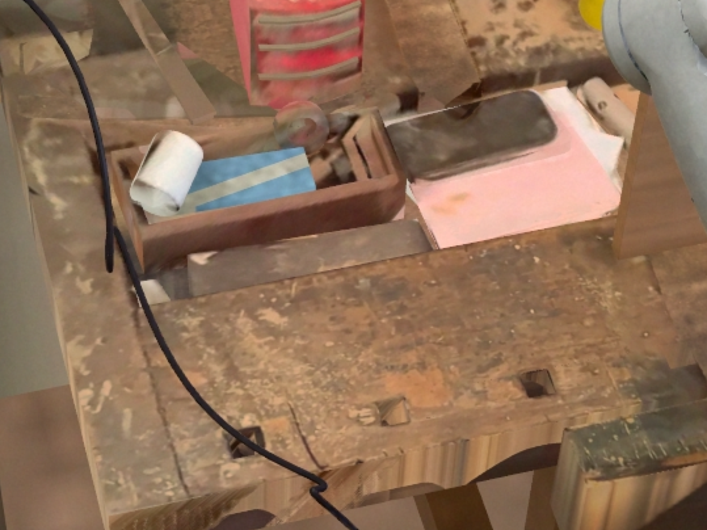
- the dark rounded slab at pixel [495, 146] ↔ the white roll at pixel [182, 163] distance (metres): 0.33
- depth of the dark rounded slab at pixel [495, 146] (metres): 2.44
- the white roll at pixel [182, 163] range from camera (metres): 2.34
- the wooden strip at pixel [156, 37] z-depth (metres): 2.49
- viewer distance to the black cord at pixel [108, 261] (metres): 2.29
